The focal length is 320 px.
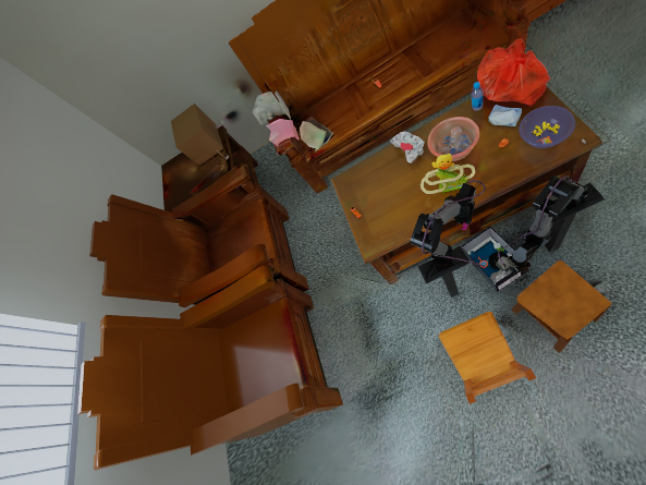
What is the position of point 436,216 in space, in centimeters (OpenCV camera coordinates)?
(42.3, -9.8, 114.6)

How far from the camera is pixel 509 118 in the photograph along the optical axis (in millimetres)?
1579

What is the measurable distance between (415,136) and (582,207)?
0.918m

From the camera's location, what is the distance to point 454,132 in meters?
1.690

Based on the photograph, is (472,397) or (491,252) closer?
(472,397)

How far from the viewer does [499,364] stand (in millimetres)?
1370

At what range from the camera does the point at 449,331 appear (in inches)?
60.31

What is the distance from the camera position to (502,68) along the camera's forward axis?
1.553 meters

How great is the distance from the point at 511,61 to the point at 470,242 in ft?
2.960

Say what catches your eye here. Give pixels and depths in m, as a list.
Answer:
- pink plastic basin [465, 125]: 1.650 m
- tissue packet [501, 117]: 1.607 m
- purple bowl [564, 124]: 1.439 m
- small wooden chair [480, 351]: 1.428 m
- toy slide track [445, 185]: 1.552 m
- red plastic bag [496, 82]: 1.582 m

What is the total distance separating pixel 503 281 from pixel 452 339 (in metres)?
0.381

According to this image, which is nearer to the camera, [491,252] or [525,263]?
[525,263]

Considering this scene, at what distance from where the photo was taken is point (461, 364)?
4.742 feet

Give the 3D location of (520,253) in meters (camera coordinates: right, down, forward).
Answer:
(0.820, 0.043, 1.231)

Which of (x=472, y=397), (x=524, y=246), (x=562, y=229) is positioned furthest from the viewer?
(x=562, y=229)

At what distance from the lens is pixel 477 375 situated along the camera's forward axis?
4.573 feet

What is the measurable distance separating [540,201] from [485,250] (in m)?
0.581

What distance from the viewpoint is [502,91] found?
1559 millimetres
